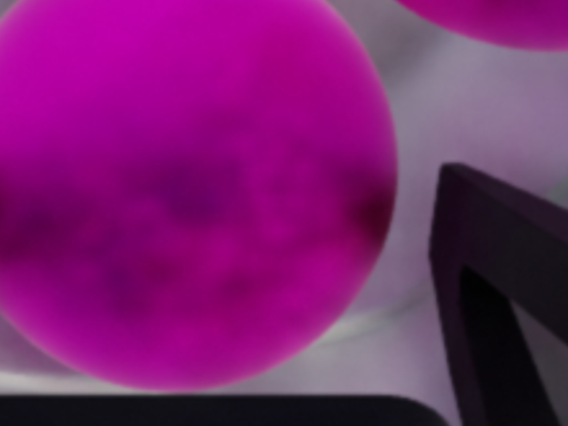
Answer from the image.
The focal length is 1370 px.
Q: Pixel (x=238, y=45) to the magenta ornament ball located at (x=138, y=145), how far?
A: 0.017m.
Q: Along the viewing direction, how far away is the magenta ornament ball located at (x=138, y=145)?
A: 0.150m.
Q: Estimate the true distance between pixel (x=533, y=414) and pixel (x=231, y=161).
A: 0.045m.
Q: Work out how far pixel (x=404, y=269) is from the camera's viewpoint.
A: 0.198m.
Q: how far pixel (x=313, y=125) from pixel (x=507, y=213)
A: 0.023m.
